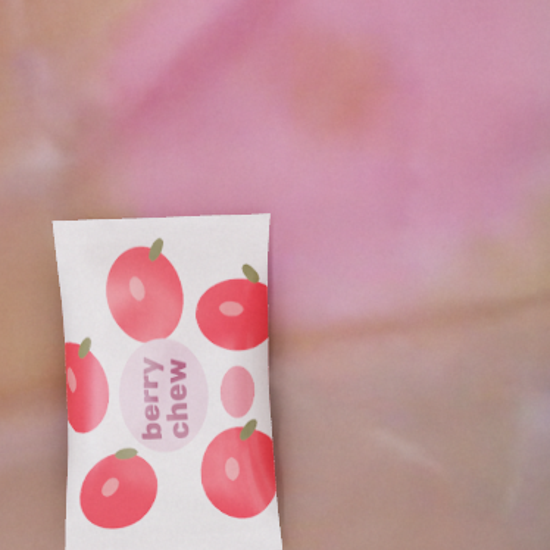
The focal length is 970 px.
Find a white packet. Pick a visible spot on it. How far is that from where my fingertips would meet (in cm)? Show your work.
Where the fingertips would meet: at (334, 160), depth: about 7.6 cm
White packet: at (181, 490), depth: about 18.8 cm
Ahead = object depth - fingertip depth = 18.8 - 7.6 = 11.2 cm
Right of the fingertips: about -2.5 cm
Down from the fingertips: about 6.3 cm
Distance = sqrt(ahead^2 + right^2 + down^2) = sqrt(11.2^2 + (-2.5)^2 + 6.3^2) = 13.1 cm
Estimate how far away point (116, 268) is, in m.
0.190
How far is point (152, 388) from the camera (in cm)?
18.4
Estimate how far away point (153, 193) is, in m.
0.193
